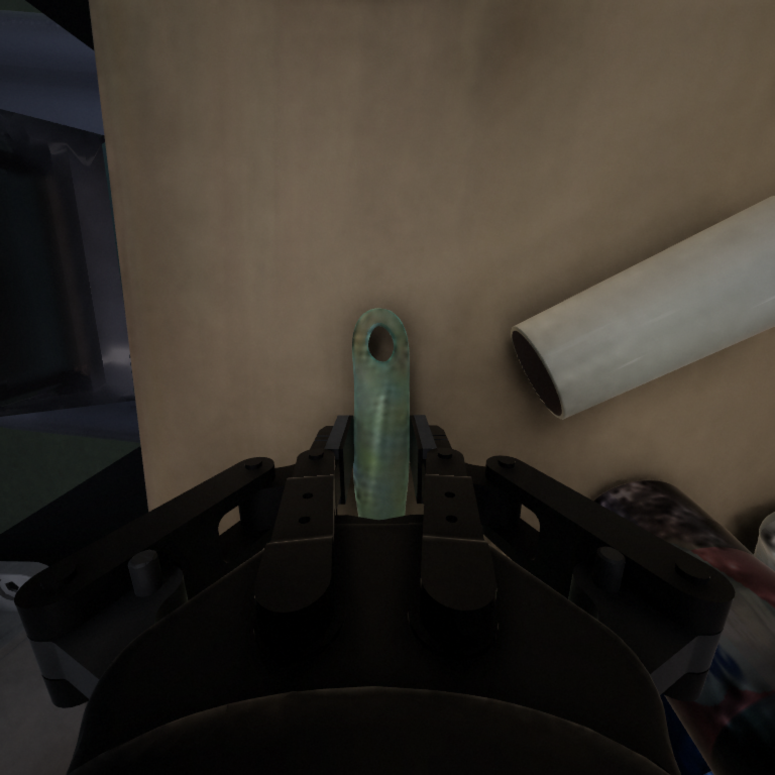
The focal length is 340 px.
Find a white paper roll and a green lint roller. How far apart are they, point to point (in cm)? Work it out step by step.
White paper roll: pixel (581, 336), depth ≈ 12.3 cm
Green lint roller: pixel (388, 479), depth ≈ 15.4 cm
Offset across the image ≈ 9.1 cm
Depth offset = 15.4 - 12.3 = 3.1 cm
Straight-line distance = √(offset across the image² + depth offset²) = √(9.1² + 3.1²) = 9.6 cm
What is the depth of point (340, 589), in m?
0.063
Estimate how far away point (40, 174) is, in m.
0.279
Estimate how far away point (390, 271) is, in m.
0.157
